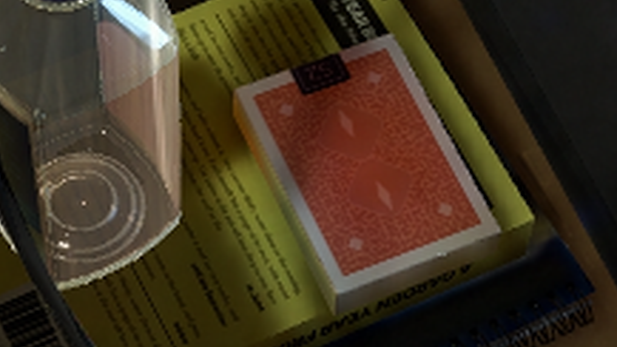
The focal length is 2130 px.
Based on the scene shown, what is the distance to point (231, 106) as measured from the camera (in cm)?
81.0

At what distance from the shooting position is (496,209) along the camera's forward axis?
795 mm

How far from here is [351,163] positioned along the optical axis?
780 mm

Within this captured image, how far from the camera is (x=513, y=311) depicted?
808mm

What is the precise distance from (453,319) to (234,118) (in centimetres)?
11.2

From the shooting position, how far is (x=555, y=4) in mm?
494

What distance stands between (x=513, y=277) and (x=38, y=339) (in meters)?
0.184

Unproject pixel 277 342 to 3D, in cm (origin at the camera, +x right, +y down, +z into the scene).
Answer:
(-1.1, 6.1, 77.4)

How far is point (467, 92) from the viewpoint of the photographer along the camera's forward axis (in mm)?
867

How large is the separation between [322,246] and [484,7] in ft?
0.880

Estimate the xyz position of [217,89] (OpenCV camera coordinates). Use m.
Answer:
(-0.035, -0.032, 0.813)

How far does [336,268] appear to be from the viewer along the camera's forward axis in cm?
75.9

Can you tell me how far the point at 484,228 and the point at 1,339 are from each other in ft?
0.584

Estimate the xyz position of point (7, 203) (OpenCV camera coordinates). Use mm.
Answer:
(-78, 8, 552)

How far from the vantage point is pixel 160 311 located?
2.521 ft

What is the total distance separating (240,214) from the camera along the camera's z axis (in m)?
0.789
